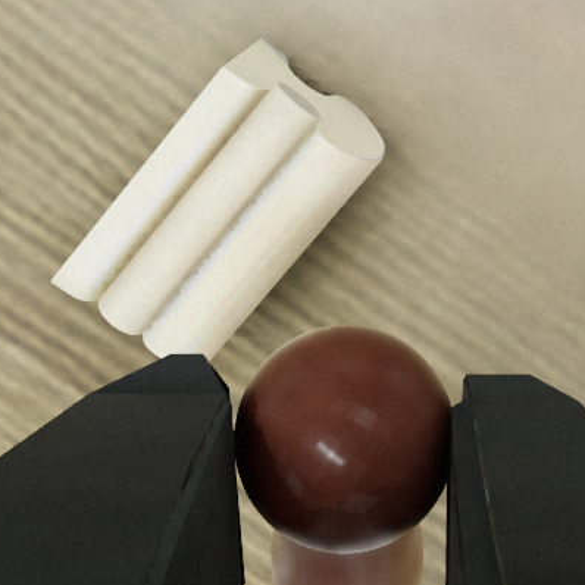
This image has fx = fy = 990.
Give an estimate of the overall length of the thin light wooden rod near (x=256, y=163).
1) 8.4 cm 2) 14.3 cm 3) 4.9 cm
3

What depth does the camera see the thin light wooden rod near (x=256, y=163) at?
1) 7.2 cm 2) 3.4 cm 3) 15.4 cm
3

